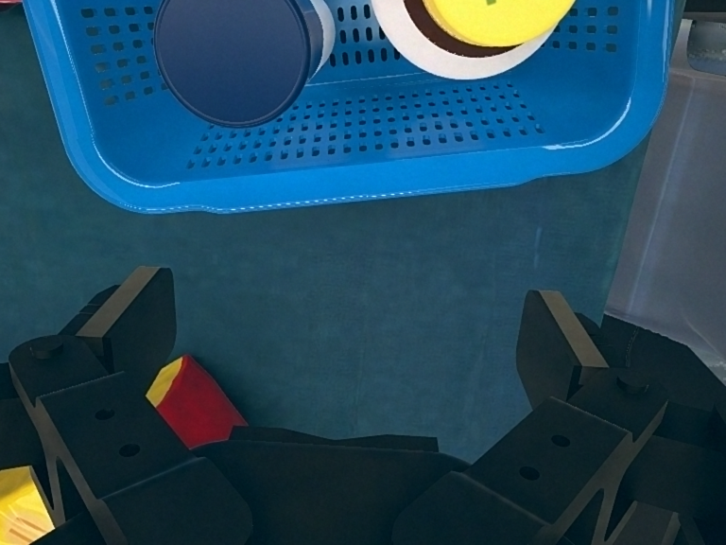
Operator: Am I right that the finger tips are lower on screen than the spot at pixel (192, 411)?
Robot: no
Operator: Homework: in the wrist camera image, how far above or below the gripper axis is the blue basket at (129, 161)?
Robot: up by 0.3 centimeters
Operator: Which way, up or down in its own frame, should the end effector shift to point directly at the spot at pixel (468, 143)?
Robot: up
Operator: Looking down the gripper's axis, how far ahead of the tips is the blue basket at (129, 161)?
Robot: around 14.6 centimeters
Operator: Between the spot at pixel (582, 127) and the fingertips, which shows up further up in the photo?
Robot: the spot at pixel (582, 127)
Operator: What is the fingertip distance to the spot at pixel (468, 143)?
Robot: around 15.5 centimeters
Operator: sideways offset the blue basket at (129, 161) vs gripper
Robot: left by 10.9 centimeters
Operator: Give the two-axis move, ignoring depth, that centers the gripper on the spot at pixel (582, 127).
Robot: right by 10.2 centimeters, then up by 1.9 centimeters
